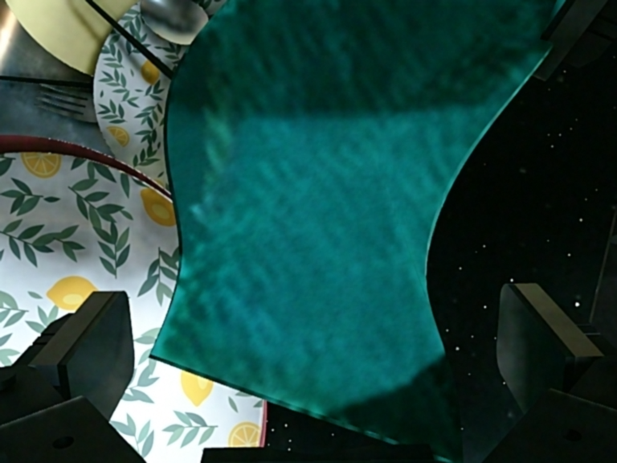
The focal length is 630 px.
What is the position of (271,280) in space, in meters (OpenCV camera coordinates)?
(-0.008, 0.010, 0.128)

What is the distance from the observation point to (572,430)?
0.252 feet

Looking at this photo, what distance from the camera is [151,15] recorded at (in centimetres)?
52.1

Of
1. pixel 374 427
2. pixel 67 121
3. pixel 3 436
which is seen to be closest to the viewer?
pixel 3 436

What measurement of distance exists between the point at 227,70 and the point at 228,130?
13 millimetres

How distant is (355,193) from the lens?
0.133 meters

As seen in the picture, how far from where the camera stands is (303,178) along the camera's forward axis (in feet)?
0.437

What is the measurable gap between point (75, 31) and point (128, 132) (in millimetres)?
101

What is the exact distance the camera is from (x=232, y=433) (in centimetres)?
24.8

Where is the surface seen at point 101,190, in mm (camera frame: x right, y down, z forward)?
(-86, -17, 261)

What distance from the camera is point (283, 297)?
128 mm

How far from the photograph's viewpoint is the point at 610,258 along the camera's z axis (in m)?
1.124

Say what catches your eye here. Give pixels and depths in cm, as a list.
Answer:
- dark chopstick (120,28): 50.5 cm
- fork (87,112): 52.8 cm

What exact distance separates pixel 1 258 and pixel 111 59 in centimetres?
29.0

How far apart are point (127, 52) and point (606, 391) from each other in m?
0.499

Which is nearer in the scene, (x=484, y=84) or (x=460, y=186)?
(x=484, y=84)

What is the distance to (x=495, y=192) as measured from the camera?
28.3cm

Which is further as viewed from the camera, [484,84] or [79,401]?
[484,84]
